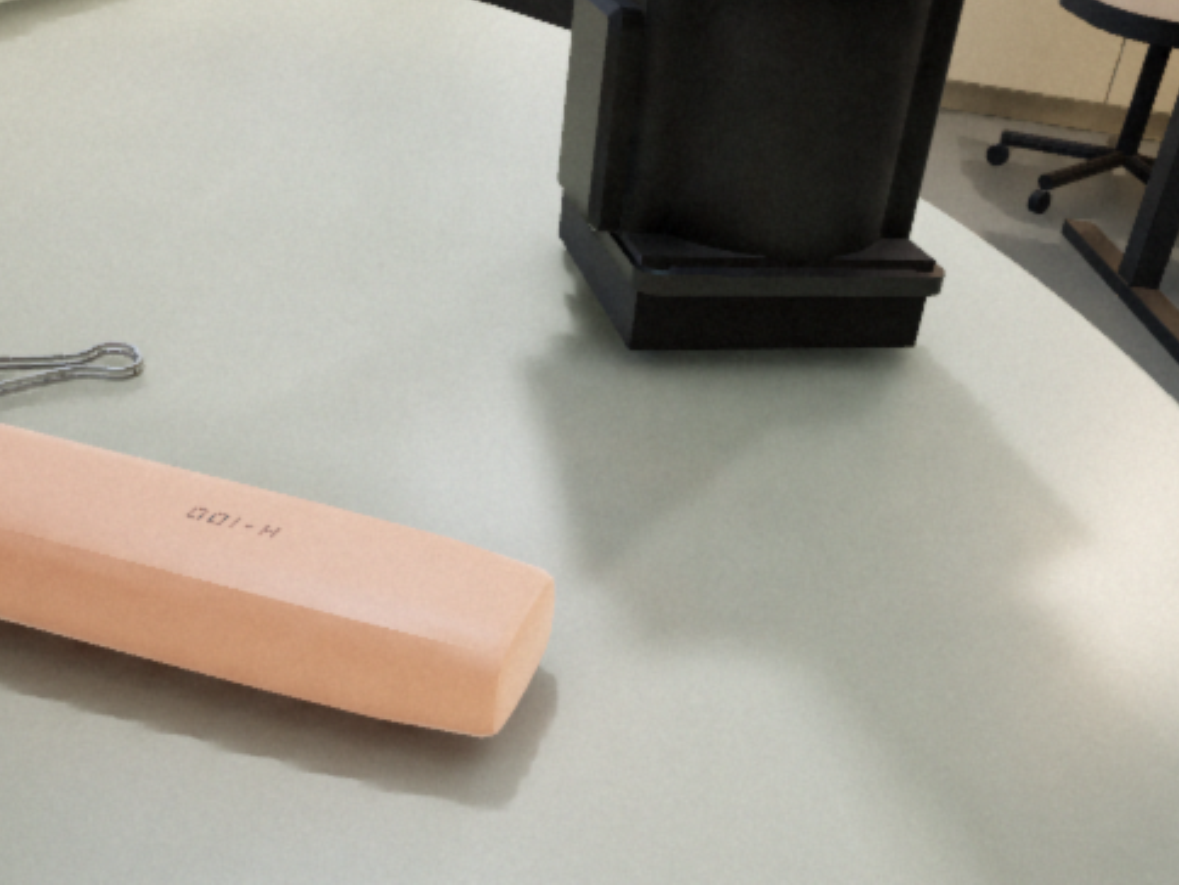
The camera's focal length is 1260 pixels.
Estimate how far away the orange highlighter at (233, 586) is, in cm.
15.0
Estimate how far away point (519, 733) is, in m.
0.145
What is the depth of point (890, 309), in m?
0.251
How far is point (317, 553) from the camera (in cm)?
14.3
